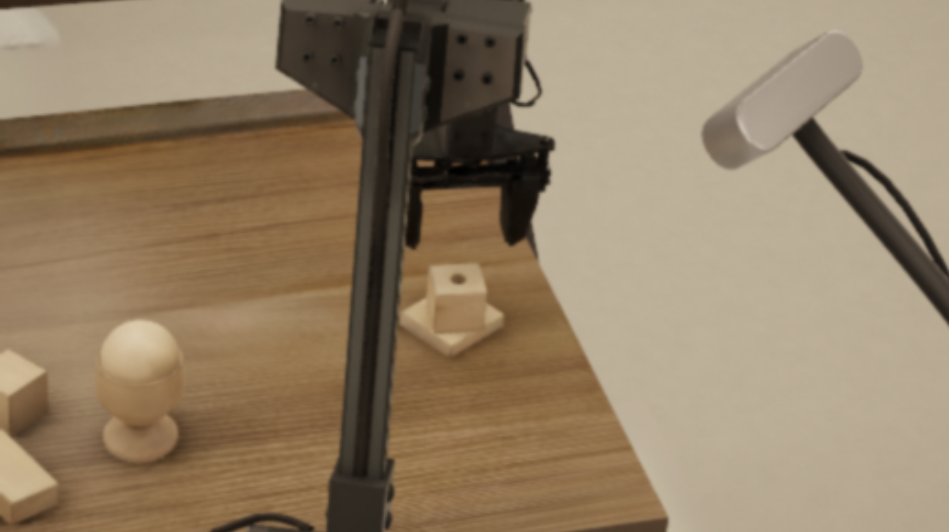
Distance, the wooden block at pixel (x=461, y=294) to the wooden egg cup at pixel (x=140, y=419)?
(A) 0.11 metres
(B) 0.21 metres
B
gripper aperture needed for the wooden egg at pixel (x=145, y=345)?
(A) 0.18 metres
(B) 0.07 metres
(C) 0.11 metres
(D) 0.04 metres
D
